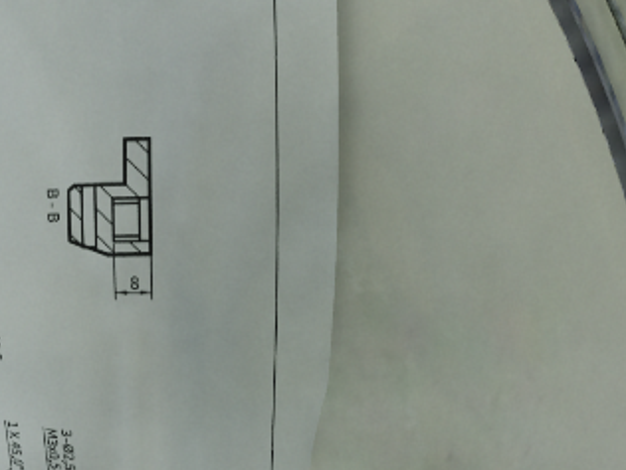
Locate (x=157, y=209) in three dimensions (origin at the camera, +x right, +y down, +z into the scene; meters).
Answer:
(-0.027, -0.005, 0.099)

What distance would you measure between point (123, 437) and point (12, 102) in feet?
0.218

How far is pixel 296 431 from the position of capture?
0.112 meters

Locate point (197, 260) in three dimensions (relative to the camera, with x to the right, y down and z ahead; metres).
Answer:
(-0.020, 0.005, 0.101)

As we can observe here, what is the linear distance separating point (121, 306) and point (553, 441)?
101 mm

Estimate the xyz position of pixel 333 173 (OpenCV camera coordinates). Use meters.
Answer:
(0.004, -0.011, 0.108)

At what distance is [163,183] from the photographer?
9.9 cm

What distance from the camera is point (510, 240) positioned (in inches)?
4.60

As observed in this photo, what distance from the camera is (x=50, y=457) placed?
101 mm

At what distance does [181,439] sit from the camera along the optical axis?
0.104m

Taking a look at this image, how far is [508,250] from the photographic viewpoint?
0.384 ft

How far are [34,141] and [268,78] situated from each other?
1.73 inches

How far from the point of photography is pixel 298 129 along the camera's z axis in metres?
0.105

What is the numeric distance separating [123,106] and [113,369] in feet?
0.157

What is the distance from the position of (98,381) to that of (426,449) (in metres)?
0.070

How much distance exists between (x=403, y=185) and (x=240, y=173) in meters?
0.032

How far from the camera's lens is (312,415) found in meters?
0.113

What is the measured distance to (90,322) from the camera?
0.324 ft
